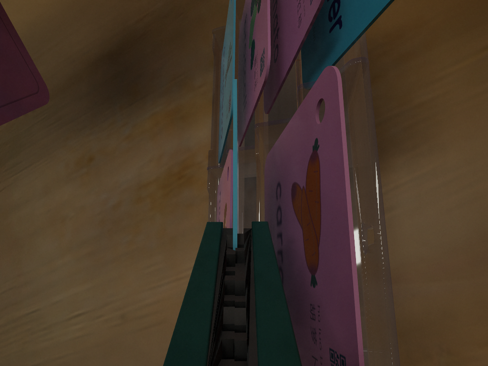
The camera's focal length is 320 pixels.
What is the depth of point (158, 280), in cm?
22.0
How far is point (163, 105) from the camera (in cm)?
25.6
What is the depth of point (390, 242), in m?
0.174
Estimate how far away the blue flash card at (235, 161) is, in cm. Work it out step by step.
Actual size ≈ 4.4 cm
Edges: (235, 79), (235, 247)
Size in pixels = 247 - 79 = 168 px
Depth = focal length * actual size / size in pixels = 320 * 4.4 / 168 = 8.4 cm
